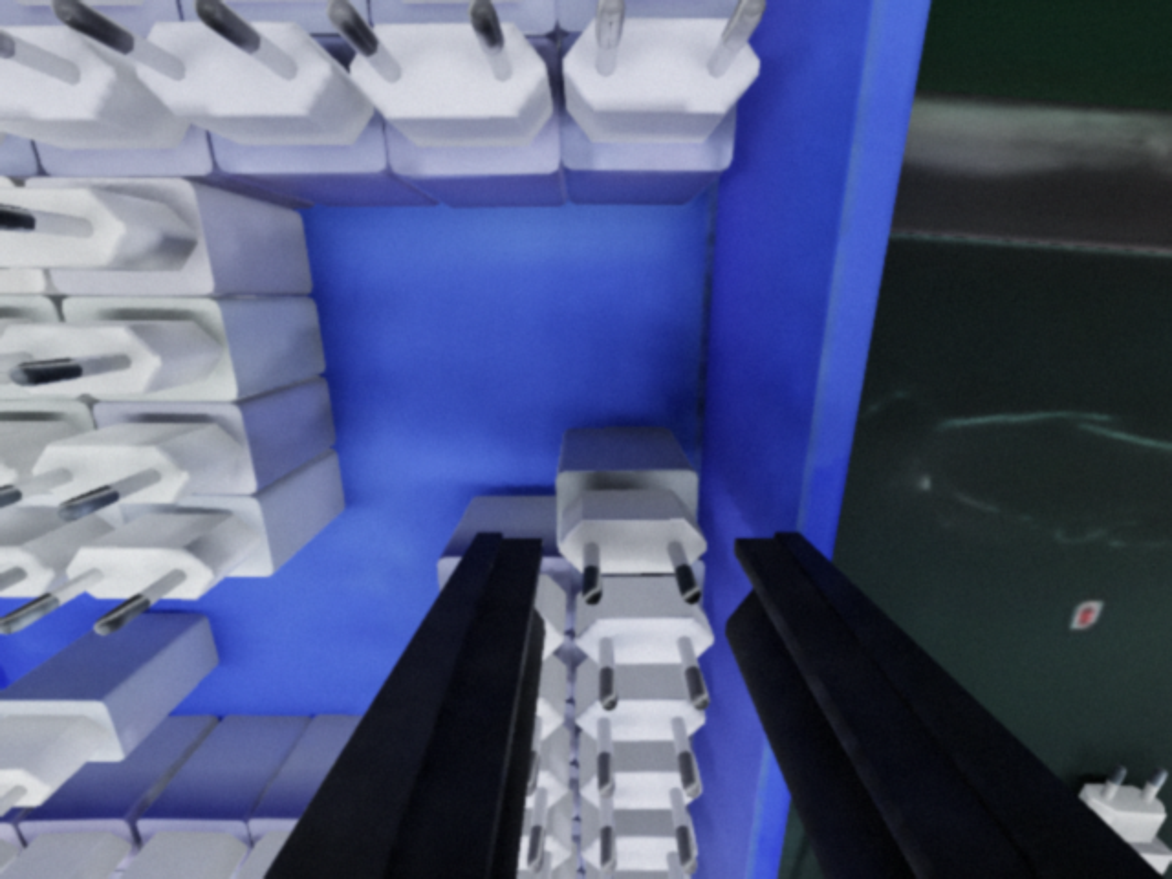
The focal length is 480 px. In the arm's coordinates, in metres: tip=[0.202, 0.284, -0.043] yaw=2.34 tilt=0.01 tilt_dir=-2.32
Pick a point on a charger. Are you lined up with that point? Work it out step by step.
Charger: pixel (636, 489)
Going straight down, the gripper lands at: (628, 537)
Error right in the image ≈ 0.003 m
Error up in the image ≈ 0.005 m
Image right, in the arm's axes = (cos(yaw), sin(yaw)) = (cos(2.34), sin(2.34)) = (-0.696, 0.718)
Image up, in the arm's axes = (-sin(yaw), cos(yaw)) = (-0.718, -0.696)
Move = error right · image right + error up · image up = 0.003 · (-0.696, 0.718) + 0.005 · (-0.718, -0.696) = (-0.006, -0.001) m
New position = tip + move = (0.202, 0.284) + (-0.006, -0.001) = (0.196, 0.283) m
Distance to move = √((-0.006)² + (-0.001)²) = 0.006 m
Lined up (within 0.02 m)? 0.006 < 0.02, so yes
